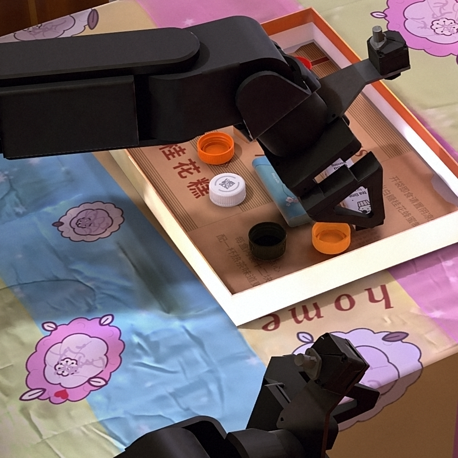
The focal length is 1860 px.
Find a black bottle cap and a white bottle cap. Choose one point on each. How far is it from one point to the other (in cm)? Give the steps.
Black bottle cap: at (265, 248), depth ~ 146.6 cm
White bottle cap: at (230, 189), depth ~ 152.3 cm
Difference in the image plane ~ 5.6 cm
Depth difference = 152.3 - 146.6 = 5.7 cm
Straight-line distance = sqrt(difference in the image plane**2 + depth difference**2) = sqrt(5.6**2 + 5.7**2) = 8.0 cm
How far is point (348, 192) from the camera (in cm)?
142.1
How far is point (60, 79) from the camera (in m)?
1.331
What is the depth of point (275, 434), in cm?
112.7
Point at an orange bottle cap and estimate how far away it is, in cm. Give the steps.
Position in the image: (212, 142)
Edge pixels: (197, 148), (233, 148)
Size in pixels = 233 - 197 = 36 px
Actual size ~ 3.1 cm
Distance = focal length * actual size / size in pixels = 1860 * 3.1 / 36 = 160.2 cm
